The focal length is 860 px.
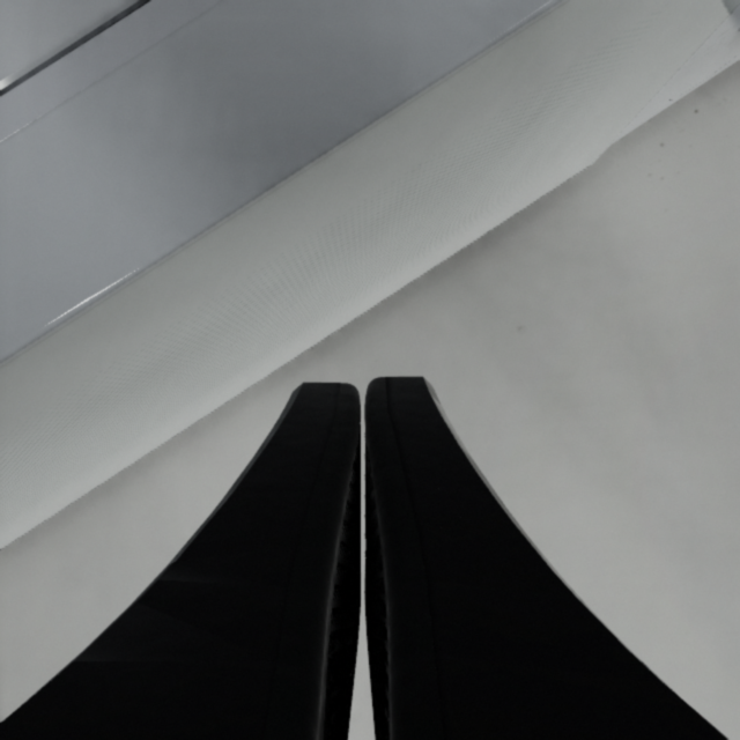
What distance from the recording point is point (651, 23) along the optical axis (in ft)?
0.574

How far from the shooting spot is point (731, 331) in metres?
0.377

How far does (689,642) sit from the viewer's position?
14.64 inches

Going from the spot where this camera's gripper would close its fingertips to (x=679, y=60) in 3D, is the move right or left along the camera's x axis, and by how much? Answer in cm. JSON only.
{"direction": "right", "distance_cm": 8.9}

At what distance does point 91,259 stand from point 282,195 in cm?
2.9

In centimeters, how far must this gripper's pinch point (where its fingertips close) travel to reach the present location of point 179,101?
6.1

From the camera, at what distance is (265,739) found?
0.040 meters

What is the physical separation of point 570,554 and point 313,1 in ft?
0.983

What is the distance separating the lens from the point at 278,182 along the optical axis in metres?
0.121

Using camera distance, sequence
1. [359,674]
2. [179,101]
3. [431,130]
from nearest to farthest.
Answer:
1. [179,101]
2. [431,130]
3. [359,674]

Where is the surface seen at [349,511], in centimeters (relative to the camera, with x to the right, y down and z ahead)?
(-0.2, 1.2, 7.2)

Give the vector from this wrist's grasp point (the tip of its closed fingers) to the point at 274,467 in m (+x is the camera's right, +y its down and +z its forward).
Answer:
(-0.006, -0.001, -0.025)

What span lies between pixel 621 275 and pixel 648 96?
116 mm

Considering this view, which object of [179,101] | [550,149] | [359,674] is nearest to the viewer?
[179,101]

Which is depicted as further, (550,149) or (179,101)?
(550,149)

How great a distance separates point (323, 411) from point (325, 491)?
0.047 feet

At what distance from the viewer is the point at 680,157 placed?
380 millimetres

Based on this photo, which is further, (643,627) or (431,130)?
(643,627)

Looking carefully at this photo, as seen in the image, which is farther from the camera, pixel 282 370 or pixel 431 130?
pixel 282 370

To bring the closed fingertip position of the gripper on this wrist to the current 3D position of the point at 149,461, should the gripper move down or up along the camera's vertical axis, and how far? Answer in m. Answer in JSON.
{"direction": "down", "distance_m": 0.031}

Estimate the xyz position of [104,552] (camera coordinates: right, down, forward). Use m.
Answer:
(-0.115, 0.079, 0.373)

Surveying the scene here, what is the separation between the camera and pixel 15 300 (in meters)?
0.120

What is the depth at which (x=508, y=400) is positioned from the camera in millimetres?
376

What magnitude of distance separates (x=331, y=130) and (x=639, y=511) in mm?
297

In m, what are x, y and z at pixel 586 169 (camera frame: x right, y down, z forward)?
(0.096, -0.089, 0.380)

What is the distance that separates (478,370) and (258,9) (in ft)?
0.877

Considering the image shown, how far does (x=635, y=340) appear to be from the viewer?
0.377 meters
